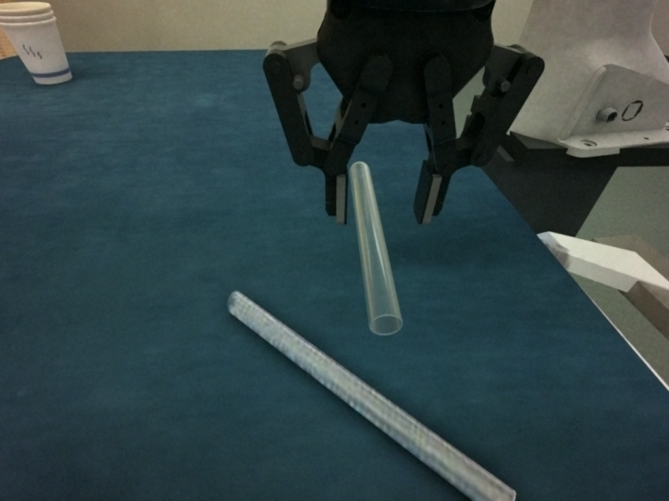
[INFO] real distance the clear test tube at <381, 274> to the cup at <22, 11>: 64.0 cm
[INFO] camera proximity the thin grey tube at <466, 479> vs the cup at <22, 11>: The thin grey tube
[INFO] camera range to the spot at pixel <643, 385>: 21.0 cm
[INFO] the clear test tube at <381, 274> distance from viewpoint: 24.3 cm
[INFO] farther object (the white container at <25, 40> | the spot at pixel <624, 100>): The white container at <25, 40>
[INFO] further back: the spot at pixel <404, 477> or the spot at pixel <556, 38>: The spot at pixel <556, 38>
